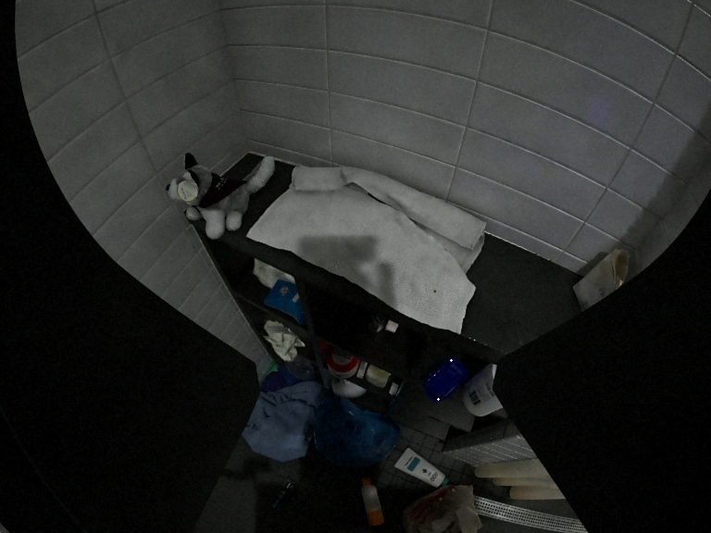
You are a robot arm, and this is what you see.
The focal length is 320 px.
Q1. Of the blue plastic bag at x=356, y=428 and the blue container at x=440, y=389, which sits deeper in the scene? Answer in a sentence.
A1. Of the blue plastic bag at x=356, y=428 and the blue container at x=440, y=389, the one with the larger depth is the blue plastic bag.

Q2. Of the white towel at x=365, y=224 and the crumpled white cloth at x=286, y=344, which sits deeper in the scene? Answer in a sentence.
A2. Of the white towel at x=365, y=224 and the crumpled white cloth at x=286, y=344, the one with the larger depth is the crumpled white cloth.

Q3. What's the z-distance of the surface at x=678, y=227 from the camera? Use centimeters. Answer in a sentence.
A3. Looking through the camera, the surface at x=678, y=227 is about 27.4 centimeters away.

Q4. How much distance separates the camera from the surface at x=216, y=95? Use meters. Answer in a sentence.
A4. Seen from the camera, the surface at x=216, y=95 lies at a depth of 0.507 meters.

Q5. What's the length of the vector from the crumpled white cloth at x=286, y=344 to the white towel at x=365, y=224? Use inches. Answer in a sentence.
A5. The 3D distance between the crumpled white cloth at x=286, y=344 and the white towel at x=365, y=224 comes to 22.1 inches.

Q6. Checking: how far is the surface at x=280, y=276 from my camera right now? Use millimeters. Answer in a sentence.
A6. Looking through the camera, the surface at x=280, y=276 is about 780 millimeters away.

